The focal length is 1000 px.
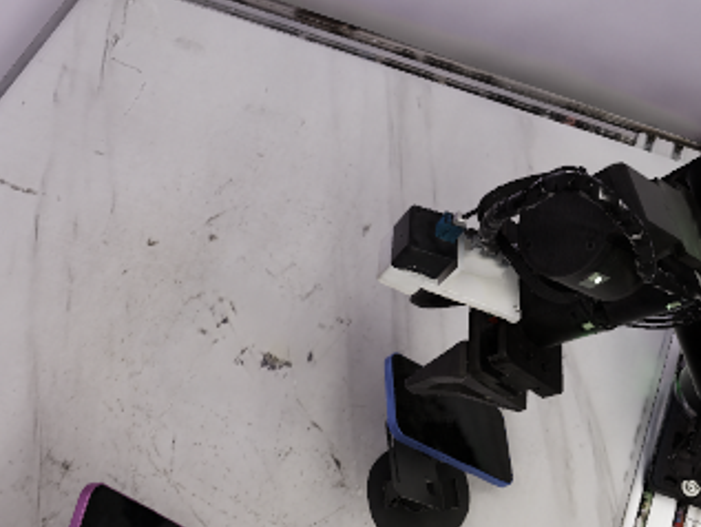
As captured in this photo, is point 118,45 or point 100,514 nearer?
point 100,514

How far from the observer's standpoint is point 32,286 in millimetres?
956

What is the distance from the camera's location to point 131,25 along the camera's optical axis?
1.095 meters

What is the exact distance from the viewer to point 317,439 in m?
0.877

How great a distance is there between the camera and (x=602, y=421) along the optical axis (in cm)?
87.0

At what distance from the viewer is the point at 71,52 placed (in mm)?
1081

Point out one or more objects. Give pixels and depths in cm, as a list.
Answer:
- dark round phone stand (405,481): 74.9 cm

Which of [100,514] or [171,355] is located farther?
[171,355]

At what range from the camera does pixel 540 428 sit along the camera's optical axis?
871 mm

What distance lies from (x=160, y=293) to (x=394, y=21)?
0.410 metres

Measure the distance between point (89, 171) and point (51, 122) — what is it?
0.244ft

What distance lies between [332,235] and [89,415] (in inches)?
10.35

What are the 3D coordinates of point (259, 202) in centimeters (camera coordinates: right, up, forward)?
(-8.7, 6.0, 98.7)

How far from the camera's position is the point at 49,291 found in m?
0.953

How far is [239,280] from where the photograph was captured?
949 mm

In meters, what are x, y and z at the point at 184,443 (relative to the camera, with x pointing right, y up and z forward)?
(-0.137, -0.149, 0.881)

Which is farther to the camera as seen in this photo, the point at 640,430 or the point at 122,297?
the point at 122,297

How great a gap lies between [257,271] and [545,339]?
395mm
